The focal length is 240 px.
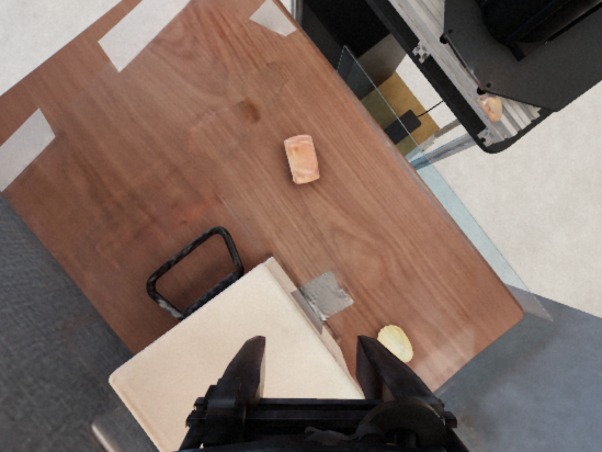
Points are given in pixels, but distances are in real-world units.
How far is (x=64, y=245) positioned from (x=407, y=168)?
1.319 ft

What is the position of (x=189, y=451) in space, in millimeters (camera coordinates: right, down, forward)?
(-34, 68, 70)

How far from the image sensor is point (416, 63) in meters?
0.31

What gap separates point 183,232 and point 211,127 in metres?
0.12

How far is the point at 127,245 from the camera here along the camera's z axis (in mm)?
260

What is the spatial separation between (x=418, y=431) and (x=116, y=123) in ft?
1.18

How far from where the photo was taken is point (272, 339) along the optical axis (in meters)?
0.17

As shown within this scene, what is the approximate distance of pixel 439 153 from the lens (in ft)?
1.37

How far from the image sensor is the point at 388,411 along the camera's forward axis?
7.9 centimetres

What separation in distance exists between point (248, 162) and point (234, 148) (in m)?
0.02

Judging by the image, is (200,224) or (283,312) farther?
(200,224)

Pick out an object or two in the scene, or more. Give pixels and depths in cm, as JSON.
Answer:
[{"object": "drawer", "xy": [218, 230], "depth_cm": 22.7}]

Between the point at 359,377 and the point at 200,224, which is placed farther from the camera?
the point at 200,224

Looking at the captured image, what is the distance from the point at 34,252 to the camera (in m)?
0.25

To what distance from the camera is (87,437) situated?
19.0 cm

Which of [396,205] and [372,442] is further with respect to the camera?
[396,205]

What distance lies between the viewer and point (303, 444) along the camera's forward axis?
0.231 feet

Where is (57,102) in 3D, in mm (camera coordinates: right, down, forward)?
(-277, -140, 255)
